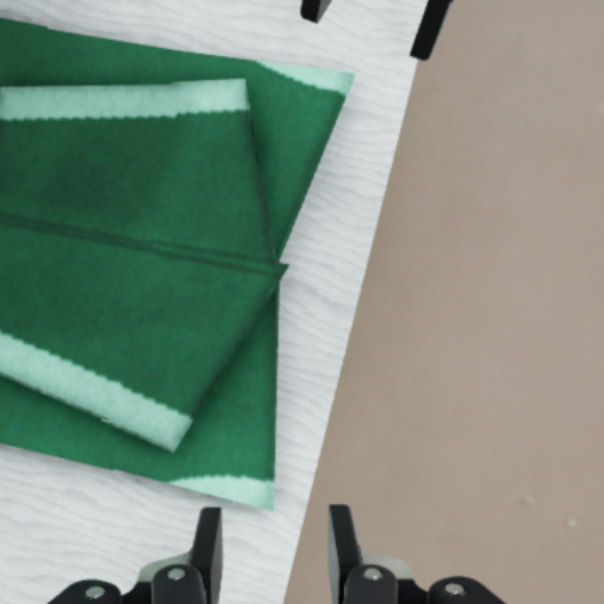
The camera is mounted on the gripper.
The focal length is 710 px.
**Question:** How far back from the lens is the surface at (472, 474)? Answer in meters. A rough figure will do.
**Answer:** ~0.36 m

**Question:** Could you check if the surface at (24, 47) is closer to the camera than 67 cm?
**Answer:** Yep

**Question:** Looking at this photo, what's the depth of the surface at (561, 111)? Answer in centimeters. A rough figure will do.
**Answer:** ~40 cm

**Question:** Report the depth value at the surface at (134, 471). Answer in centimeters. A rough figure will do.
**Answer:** ~26 cm

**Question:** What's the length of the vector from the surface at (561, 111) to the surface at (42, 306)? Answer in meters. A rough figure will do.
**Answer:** ~0.29 m

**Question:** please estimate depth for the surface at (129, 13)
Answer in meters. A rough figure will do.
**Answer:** ~0.31 m

